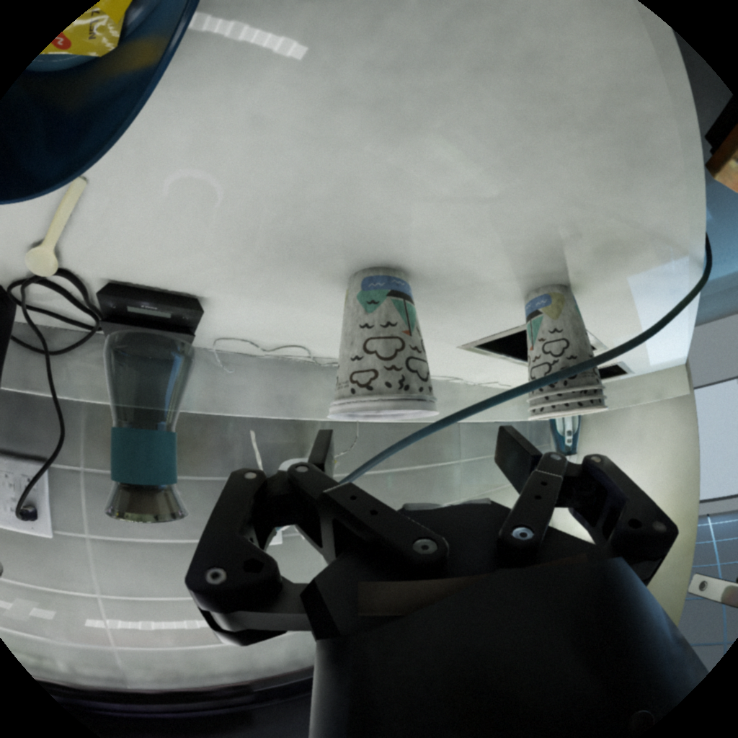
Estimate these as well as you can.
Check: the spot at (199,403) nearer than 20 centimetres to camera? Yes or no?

No.

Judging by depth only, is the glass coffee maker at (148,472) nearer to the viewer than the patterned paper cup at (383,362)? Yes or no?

No.

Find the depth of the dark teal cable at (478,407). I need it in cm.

26.3 centimetres.

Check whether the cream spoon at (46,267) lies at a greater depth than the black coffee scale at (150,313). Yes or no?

No.

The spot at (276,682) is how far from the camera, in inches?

13.7 inches.

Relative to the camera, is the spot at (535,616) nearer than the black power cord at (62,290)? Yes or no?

Yes.

